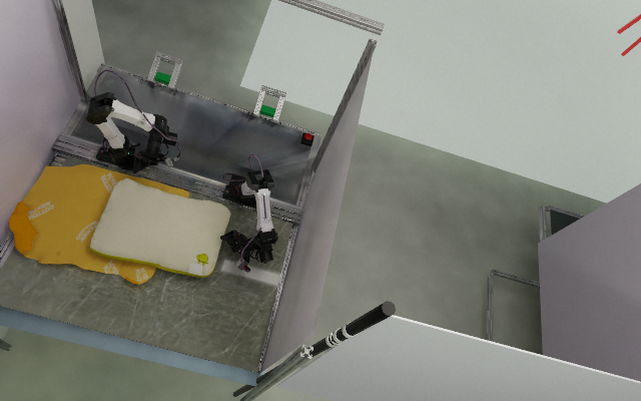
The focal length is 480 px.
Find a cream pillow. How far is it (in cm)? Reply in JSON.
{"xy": [132, 237], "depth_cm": 202.7}
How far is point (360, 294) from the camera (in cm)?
308.5
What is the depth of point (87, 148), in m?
2.258
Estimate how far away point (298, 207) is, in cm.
239.1
